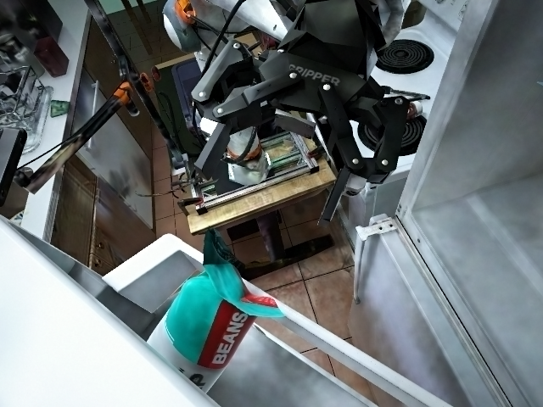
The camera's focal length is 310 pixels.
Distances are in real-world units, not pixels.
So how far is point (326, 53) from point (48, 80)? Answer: 182.8 centimeters
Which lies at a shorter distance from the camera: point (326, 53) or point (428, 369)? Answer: point (326, 53)
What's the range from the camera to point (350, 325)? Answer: 141.4 centimeters
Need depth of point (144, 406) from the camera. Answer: 10.1 centimeters
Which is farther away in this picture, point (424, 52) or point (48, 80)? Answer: point (48, 80)
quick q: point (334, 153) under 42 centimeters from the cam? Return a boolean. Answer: true
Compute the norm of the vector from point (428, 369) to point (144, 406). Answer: 68.9 centimeters
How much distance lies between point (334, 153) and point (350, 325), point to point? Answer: 136.1 centimeters
